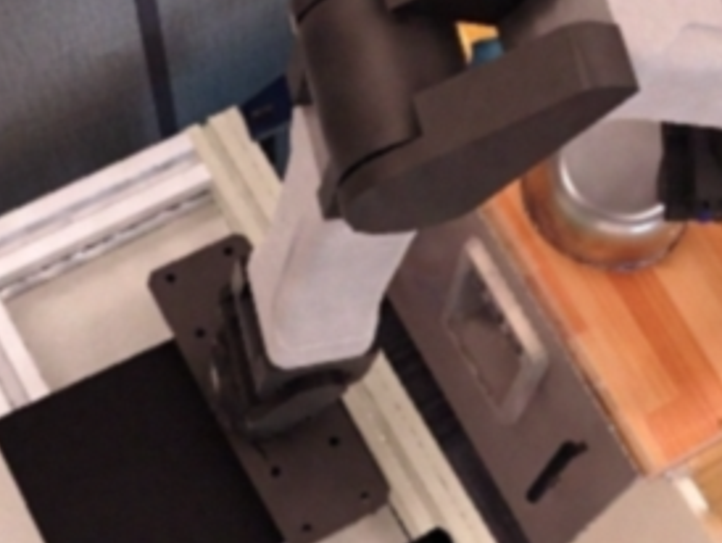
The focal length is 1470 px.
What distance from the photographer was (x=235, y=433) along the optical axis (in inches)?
35.41

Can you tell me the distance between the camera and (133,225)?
1.02 metres

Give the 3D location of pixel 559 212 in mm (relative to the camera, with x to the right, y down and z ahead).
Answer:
(130, -39, 955)

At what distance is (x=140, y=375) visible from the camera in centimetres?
93.1

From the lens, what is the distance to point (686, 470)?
39.95 inches

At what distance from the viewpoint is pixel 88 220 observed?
98.4 cm

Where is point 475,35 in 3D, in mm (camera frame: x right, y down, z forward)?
(79, -161, 1013)

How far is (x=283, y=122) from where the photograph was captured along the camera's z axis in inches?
39.47

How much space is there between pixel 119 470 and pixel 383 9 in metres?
0.45

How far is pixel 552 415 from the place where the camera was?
45.11 inches

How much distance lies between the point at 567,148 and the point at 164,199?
0.27 metres

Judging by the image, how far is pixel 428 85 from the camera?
0.54m

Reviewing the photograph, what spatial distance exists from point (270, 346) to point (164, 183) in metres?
0.27

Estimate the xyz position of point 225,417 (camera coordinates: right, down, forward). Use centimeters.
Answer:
(-8.2, 8.9, 89.4)

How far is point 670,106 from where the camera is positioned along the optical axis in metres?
0.59
